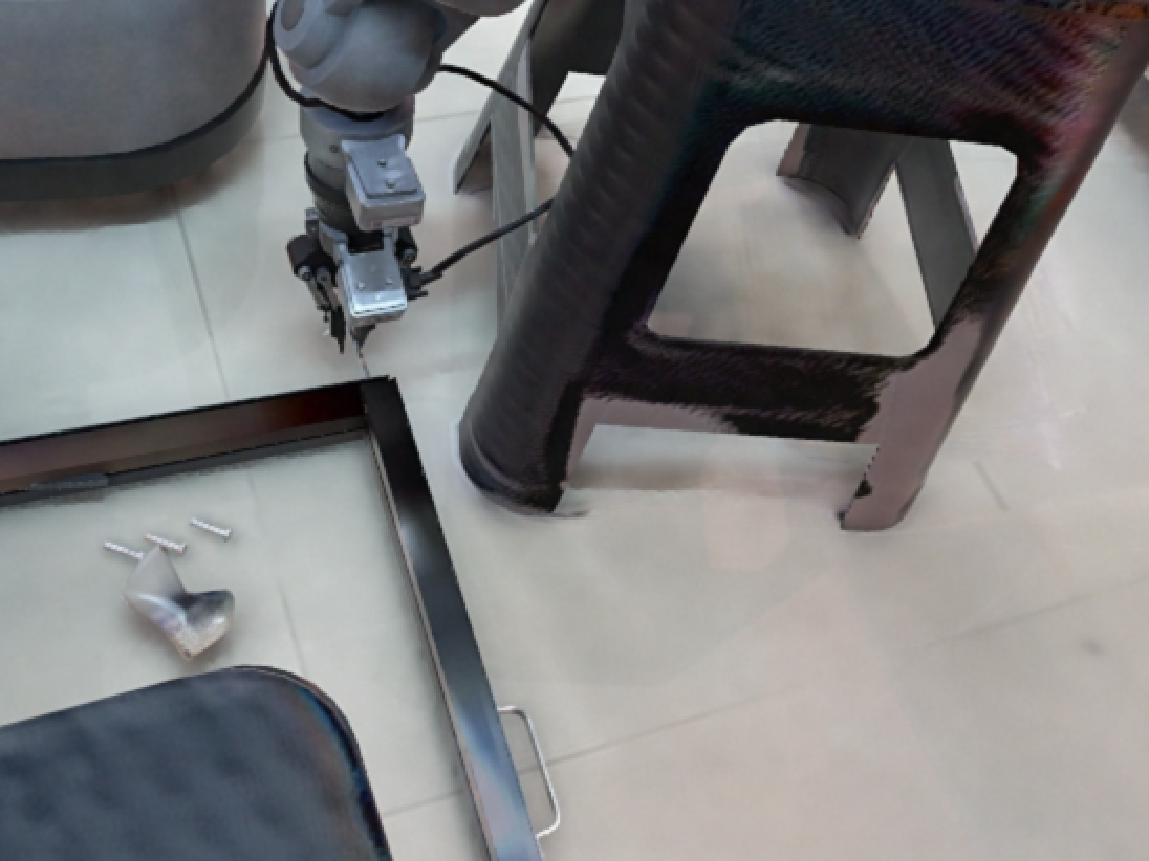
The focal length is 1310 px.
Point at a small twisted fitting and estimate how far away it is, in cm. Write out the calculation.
Pixel: (204, 610)
Endpoints: (140, 560), (220, 636)
Apparent size = sqrt((220 - 140)^2 + (636 - 560)^2) = 110 px
True size: about 7.5 cm
Distance from the camera = focal length * true size / apparent size = 1310 * 7.5 / 110 = 89.3 cm
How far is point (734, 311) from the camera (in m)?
1.166
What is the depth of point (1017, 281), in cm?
84.9
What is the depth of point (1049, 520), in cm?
109.4
